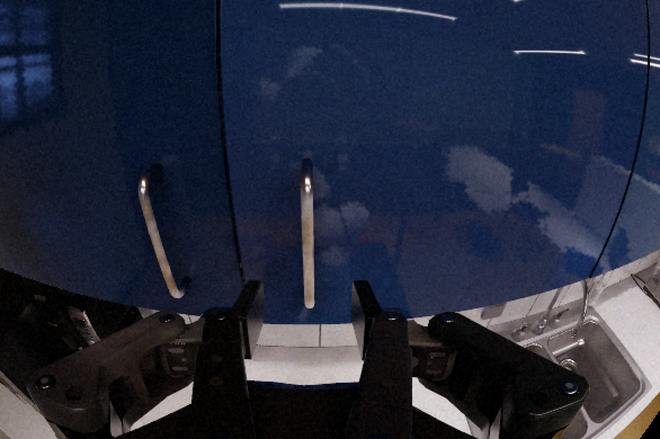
the spot at pixel (193,1) distance from fingertips ... 184 mm
end effector tip to the spot at pixel (171,179) distance ... 127 mm
fingertip-to-spot at pixel (161,161) displacement ... 104 mm left, 70 mm up and 52 mm forward
